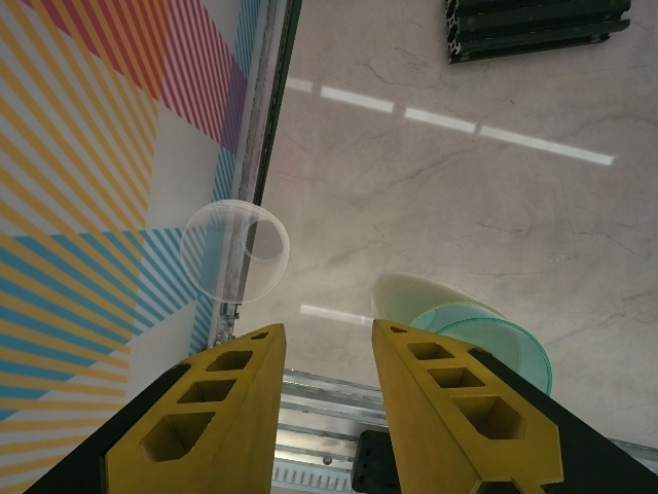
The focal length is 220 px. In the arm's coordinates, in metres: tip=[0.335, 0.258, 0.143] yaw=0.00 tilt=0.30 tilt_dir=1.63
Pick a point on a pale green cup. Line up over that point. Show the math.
Pale green cup: at (400, 289)
Spot straight below the gripper: (326, 260)
Gap right in the image ≈ 0.057 m
Gap up in the image ≈ -0.010 m
Image right, in the arm's axes = (cos(yaw), sin(yaw)) = (cos(0.00), sin(0.00)) = (1.000, 0.000)
Image up, in the arm's axes = (-sin(yaw), cos(yaw)) = (0.000, 1.000)
Move = gap right * image right + gap up * image up = 0.057 * (1.000, 0.000) + (-0.010) * (0.000, 1.000) = (0.057, -0.010) m
Goal = tip + move = (0.335, 0.258) + (0.057, -0.010) = (0.392, 0.248) m
Distance to move = sqrt(0.057^2 + (-0.010)^2) = 0.058 m
Already lined up (within 0.02 m)? 0.058 >= 0.02, so no
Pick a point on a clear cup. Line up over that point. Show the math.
Clear cup: at (223, 246)
Spot straight below the gripper: (326, 260)
Gap right in the image ≈ -0.095 m
Gap up in the image ≈ 0.023 m
Image right, in the arm's axes = (cos(yaw), sin(yaw)) = (cos(0.00), sin(0.00)) = (1.000, 0.000)
Image up, in the arm's axes = (-sin(yaw), cos(yaw)) = (0.000, 1.000)
Move = gap right * image right + gap up * image up = -0.095 * (1.000, 0.000) + 0.023 * (0.000, 1.000) = (-0.095, 0.023) m
Goal = tip + move = (0.335, 0.258) + (-0.095, 0.023) = (0.240, 0.281) m
Distance to move = sqrt((-0.095)^2 + 0.023^2) = 0.098 m
Already lined up (within 0.02 m)? 0.098 >= 0.02, so no
